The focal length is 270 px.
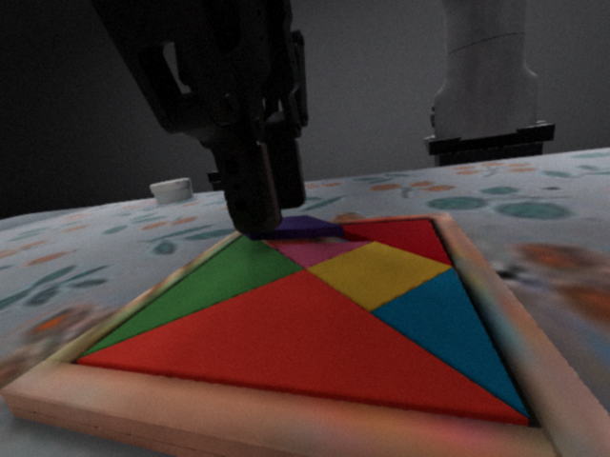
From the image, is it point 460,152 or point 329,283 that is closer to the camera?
point 329,283

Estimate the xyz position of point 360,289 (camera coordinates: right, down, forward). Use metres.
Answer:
(0.016, 0.018, 0.078)

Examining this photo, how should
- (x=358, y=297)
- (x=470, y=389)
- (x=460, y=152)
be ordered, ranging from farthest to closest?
1. (x=460, y=152)
2. (x=358, y=297)
3. (x=470, y=389)

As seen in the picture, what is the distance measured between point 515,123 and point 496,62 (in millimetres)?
96

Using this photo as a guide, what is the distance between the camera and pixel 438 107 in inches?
18.68

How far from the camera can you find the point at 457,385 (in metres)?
0.045

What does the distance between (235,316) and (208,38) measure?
0.262 ft

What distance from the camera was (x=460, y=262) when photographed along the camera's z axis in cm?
8.4

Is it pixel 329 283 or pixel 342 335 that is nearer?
pixel 342 335

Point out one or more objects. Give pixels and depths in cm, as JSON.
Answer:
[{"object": "pale round jar", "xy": [183, 186], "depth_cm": 39.3}]

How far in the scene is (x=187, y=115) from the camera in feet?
0.275

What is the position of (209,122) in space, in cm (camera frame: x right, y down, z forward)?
(-3.0, -3.4, 8.4)

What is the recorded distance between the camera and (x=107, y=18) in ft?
0.232

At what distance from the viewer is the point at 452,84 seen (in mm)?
447

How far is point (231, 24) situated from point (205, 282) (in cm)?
9.4

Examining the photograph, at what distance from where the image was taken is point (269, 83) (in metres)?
0.135

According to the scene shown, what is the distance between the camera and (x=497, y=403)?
42 millimetres
